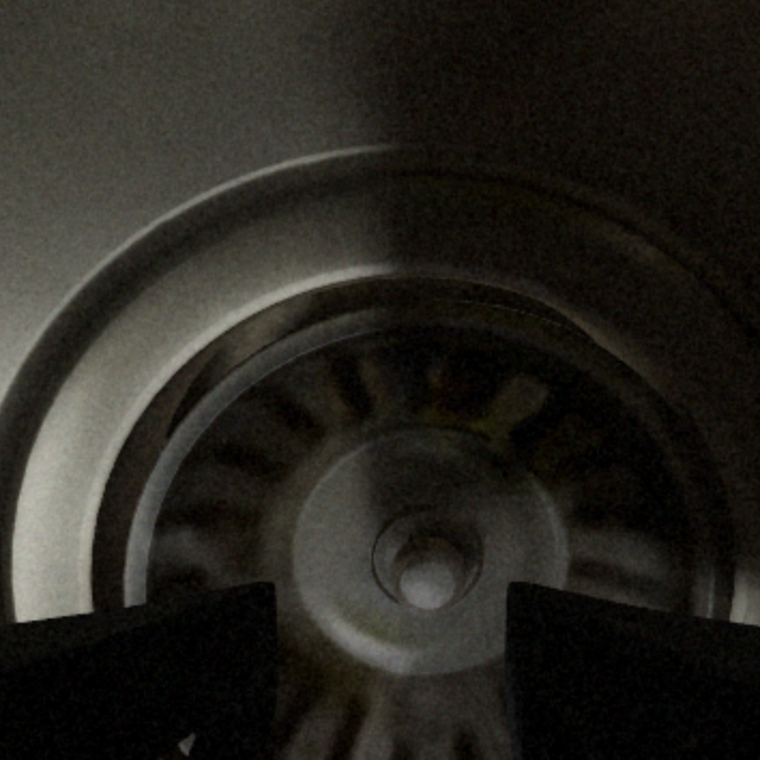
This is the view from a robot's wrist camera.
Operator: Which way should the end effector shift to line up with pixel (612, 597), left or right?
Robot: Relative to my fingers, pixel (612, 597) is on my right.
Operator: Needed: the hand-frame displacement taking the fingertips to pixel (177, 366). (Unit: centimetres)
Robot: Measured from the fingertips in the gripper frame, pixel (177, 366) lies 2.7 centimetres left, 3.2 centimetres up and 0.9 centimetres forward.
Operator: how far forward along the tool axis is pixel (612, 597) relative to the finger tips
(Unit: centimetres)
Robot: Measured along the approach axis, the fingertips are short of pixel (612, 597) by 2.2 centimetres.
